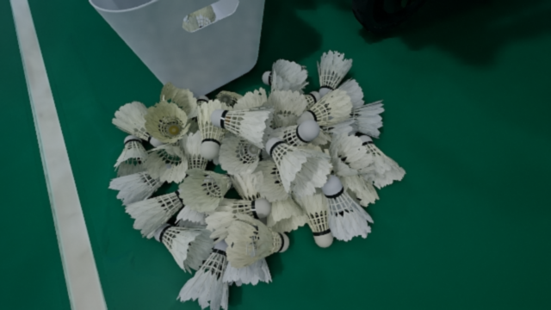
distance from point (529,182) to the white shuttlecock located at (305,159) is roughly 38 centimeters
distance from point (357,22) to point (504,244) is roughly 49 centimeters
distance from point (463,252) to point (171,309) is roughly 41 centimeters
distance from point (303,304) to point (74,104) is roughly 56 centimeters
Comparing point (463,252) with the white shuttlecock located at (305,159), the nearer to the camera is the white shuttlecock located at (305,159).
